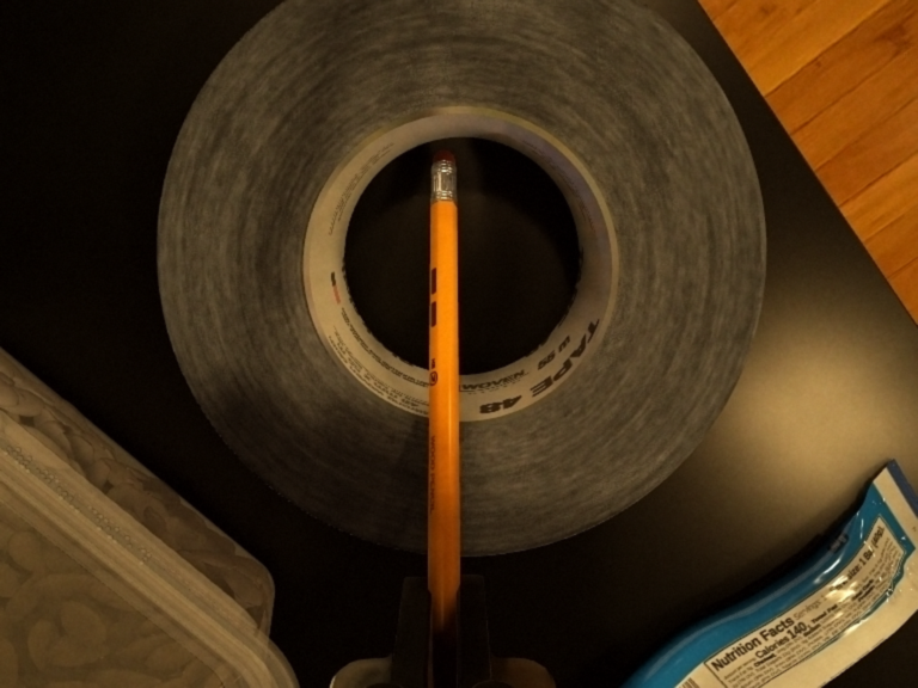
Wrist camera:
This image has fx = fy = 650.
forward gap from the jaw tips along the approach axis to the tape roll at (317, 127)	2.5 centimetres
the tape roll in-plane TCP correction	left: 3.1 centimetres / up: 11.7 centimetres
